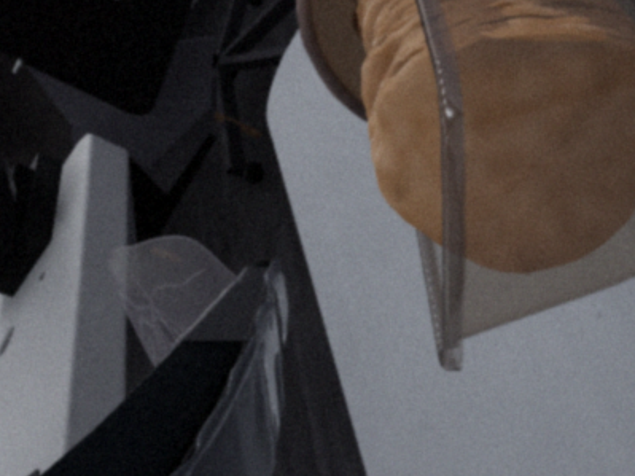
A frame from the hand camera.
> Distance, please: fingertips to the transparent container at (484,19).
0.046 m
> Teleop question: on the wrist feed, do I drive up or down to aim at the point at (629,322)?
down
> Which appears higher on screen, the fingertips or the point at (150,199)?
the point at (150,199)
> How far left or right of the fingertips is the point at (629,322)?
right by 0.055 m
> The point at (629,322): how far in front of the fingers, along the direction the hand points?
0.113 m
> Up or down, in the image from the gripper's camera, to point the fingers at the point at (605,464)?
down
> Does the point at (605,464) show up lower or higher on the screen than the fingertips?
lower
